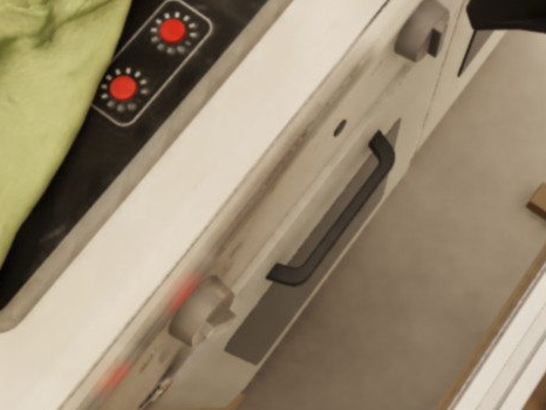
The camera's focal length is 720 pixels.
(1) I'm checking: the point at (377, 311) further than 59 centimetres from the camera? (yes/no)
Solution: yes
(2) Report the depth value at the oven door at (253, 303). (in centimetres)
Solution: I'd estimate 47.9 centimetres.
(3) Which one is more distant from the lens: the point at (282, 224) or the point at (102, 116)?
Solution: My answer is the point at (282, 224).
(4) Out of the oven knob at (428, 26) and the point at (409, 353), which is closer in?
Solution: The oven knob at (428, 26) sits closer.
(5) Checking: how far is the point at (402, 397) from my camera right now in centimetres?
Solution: 81.0 centimetres or so.
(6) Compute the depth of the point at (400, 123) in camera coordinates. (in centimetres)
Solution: Estimated at 53.3 centimetres.
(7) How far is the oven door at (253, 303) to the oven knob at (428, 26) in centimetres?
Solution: 21.2 centimetres
